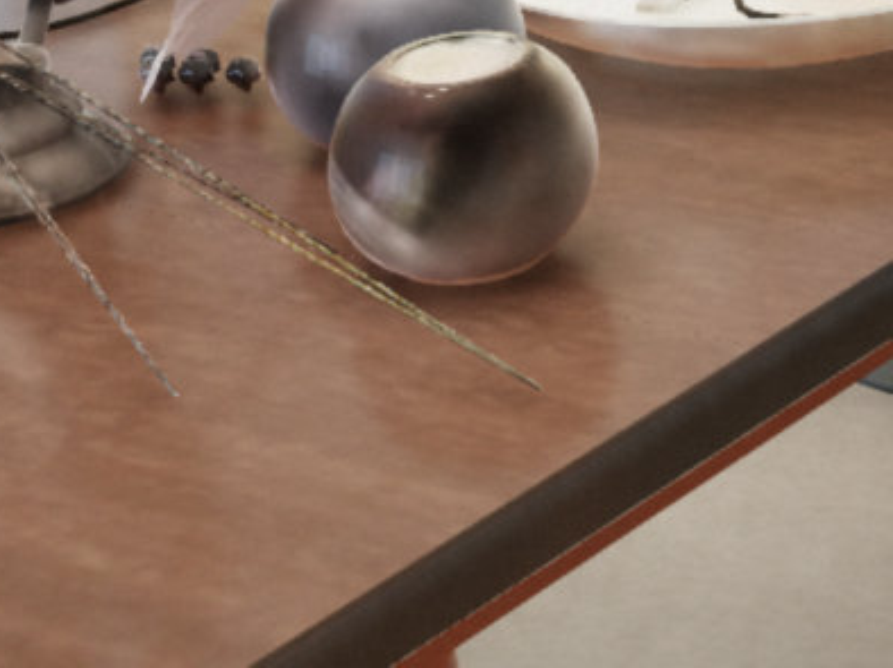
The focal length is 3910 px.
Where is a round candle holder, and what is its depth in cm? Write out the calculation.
Location: (495, 136)
Endpoints: (329, 158), (597, 158)
Size in the image = 597 - 329 = 268 px
Actual size ≈ 7.4 cm
Depth = focal length × actual size / size in the image = 3910 × 7.4 / 268 = 108.0 cm
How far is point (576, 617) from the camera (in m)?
2.52
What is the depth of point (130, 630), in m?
0.92
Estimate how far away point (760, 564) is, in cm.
255.8
